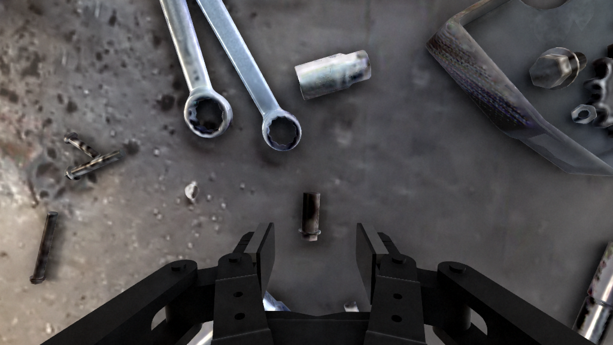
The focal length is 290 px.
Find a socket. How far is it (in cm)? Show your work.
Location: (309, 78)
Edge pixels: (298, 83), (369, 63)
Span in pixels = √((369 - 298)² + (83 - 63)²) = 74 px
Physical span ≈ 4.3 cm
Depth = focal length · physical span / span in pixels = 290 · 4.3 / 74 = 16.9 cm
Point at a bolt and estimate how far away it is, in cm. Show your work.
Location: (313, 207)
Edge pixels: (309, 191), (309, 241)
Span in pixels = 241 - 191 = 50 px
Physical span ≈ 3.1 cm
Depth = focal length · physical span / span in pixels = 290 · 3.1 / 50 = 18.0 cm
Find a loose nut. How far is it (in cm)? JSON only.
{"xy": [591, 112], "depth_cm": 17.1}
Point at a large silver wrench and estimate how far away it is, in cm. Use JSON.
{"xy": [228, 31], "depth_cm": 17.9}
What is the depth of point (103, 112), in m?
0.193
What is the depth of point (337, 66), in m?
0.168
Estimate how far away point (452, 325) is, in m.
0.098
